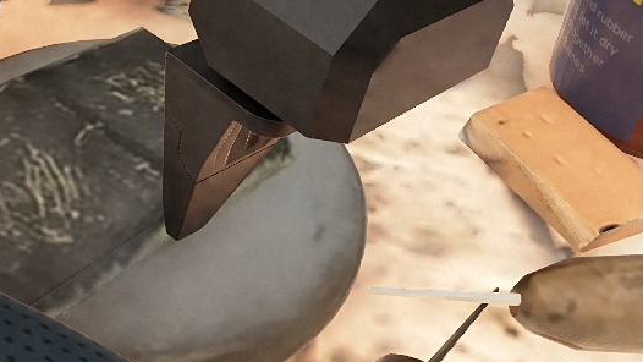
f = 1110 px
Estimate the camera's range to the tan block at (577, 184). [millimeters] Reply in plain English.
Relative to the camera, the tan block at (577, 184) sits at a depth of 342 mm.

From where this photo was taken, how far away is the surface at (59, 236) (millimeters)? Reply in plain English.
From the viewpoint of this photo, the surface at (59, 236) is 282 mm away.

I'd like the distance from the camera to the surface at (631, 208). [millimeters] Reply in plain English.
In this image, the depth of the surface at (631, 208) is roughly 338 mm.

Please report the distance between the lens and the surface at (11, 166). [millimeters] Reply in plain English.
From where the picture was taken, the surface at (11, 166) is about 296 mm away.

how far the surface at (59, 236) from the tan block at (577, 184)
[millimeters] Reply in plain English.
The distance from the surface at (59, 236) to the tan block at (577, 184) is 157 mm.

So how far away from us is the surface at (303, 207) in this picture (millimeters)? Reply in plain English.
The estimated depth of the surface at (303, 207) from the camera is 319 mm.

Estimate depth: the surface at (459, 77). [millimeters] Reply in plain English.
The z-distance from the camera to the surface at (459, 77) is 229 mm.

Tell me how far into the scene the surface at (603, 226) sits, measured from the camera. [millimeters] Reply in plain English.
In this image, the depth of the surface at (603, 226) is roughly 330 mm.

